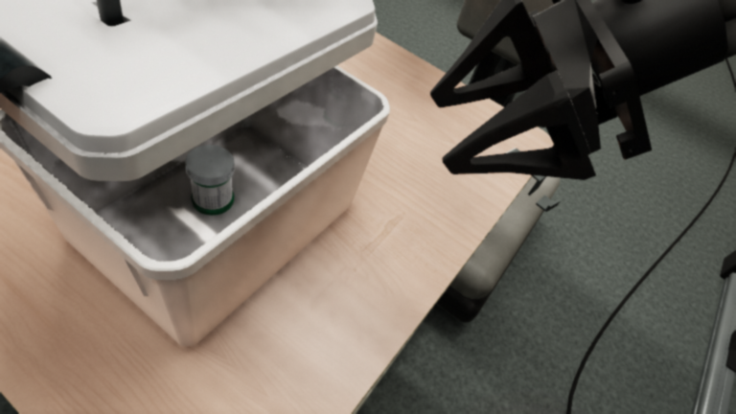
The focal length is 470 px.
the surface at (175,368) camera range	353 mm.
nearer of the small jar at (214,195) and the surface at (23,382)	The surface at (23,382).
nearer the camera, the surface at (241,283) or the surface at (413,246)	The surface at (241,283).
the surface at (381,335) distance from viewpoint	403 mm.
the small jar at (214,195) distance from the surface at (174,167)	75 mm.
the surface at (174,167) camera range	467 mm.
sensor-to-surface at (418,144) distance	570 mm.
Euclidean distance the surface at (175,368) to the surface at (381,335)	163 mm.
